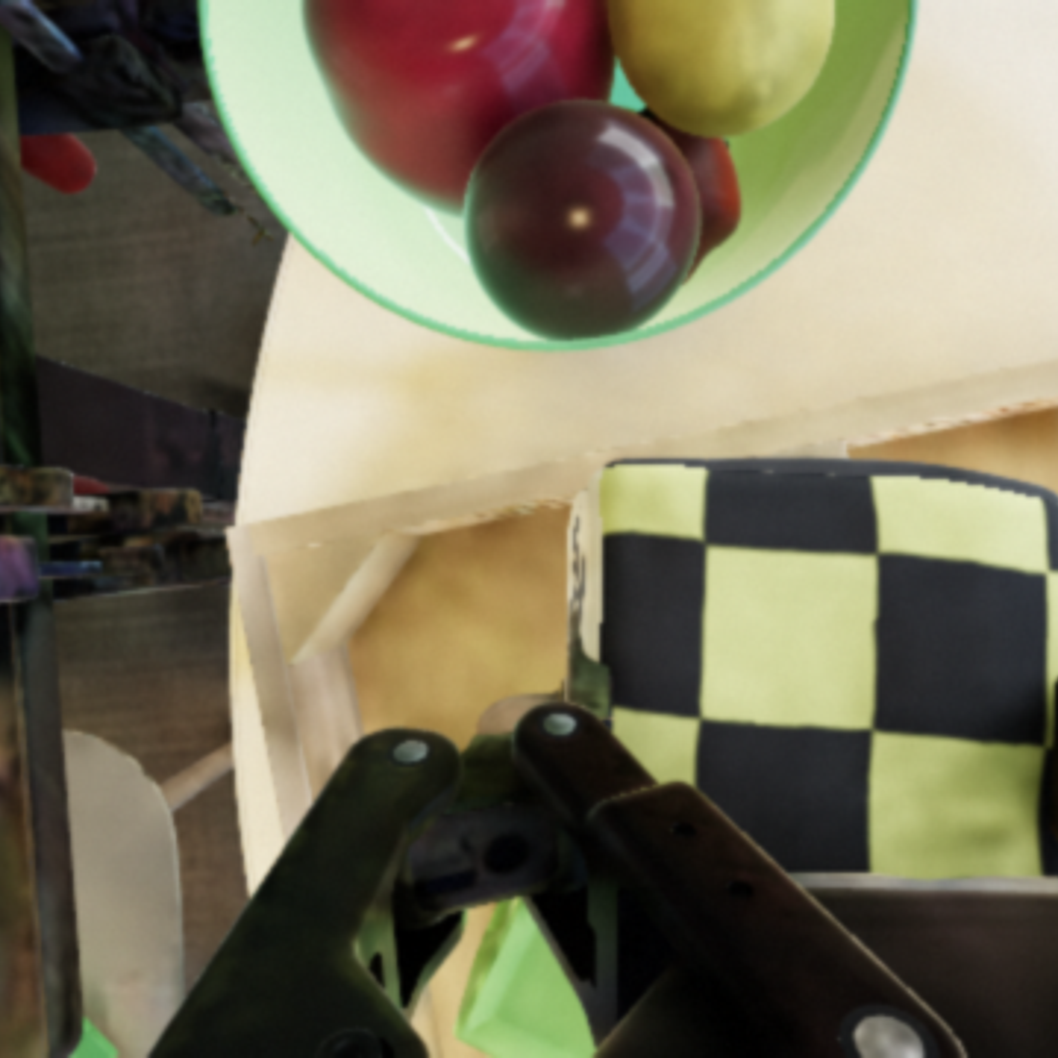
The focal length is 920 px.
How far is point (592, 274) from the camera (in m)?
0.196
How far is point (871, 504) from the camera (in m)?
0.135
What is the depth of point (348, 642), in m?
0.274
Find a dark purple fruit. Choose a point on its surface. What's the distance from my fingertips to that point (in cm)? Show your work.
Where the fingertips would meet: pixel (787, 647), depth ≈ 16.8 cm
Dark purple fruit: pixel (571, 260), depth ≈ 19.4 cm
Ahead = object depth - fingertip depth = 19.4 - 16.8 = 2.6 cm
Right of the fingertips ≈ -3.9 cm
Down from the fingertips ≈ -7.9 cm
Total distance = √(ahead² + right² + down²) = √(2.6² + (-3.9)² + (-7.9)²) = 9.2 cm
